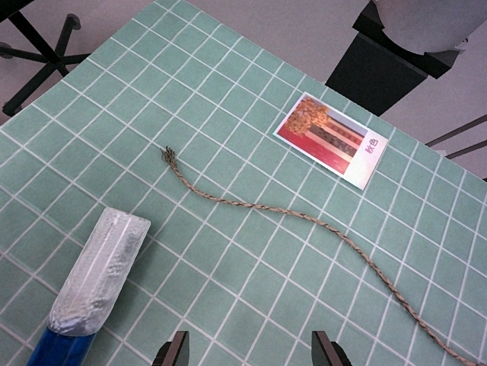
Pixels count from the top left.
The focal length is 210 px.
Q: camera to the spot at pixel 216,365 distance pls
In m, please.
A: I'd estimate 0.211 m.
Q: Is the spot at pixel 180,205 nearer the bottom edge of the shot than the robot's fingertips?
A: No.
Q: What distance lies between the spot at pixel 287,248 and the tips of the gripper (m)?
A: Estimated at 0.129 m.
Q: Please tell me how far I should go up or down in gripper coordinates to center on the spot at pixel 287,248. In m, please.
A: You'd move 0.017 m up.
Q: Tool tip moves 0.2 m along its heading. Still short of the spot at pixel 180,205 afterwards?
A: no
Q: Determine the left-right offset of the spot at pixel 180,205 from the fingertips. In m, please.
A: About 0.079 m left.
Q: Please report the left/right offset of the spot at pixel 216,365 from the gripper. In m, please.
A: Estimate: 0.032 m left.
